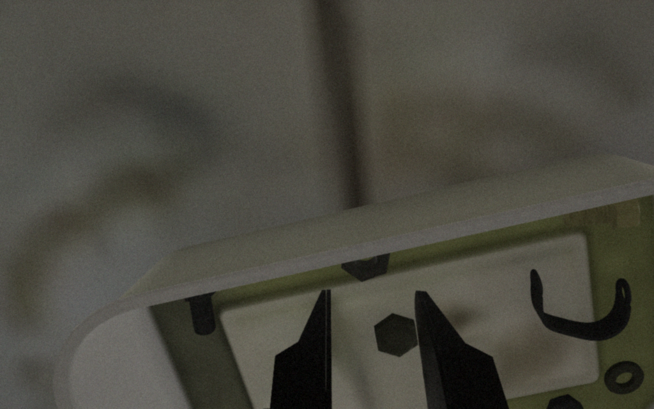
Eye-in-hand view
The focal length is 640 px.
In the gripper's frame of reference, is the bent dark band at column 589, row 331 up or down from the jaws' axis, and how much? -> Down by 1.0 inches
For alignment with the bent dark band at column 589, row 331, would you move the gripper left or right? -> Right
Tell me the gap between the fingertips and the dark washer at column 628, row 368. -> 4.0 inches
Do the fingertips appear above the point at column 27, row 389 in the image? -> Yes
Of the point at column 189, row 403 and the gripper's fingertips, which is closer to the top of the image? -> The gripper's fingertips
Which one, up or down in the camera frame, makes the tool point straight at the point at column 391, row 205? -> Up
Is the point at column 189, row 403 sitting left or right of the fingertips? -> Left
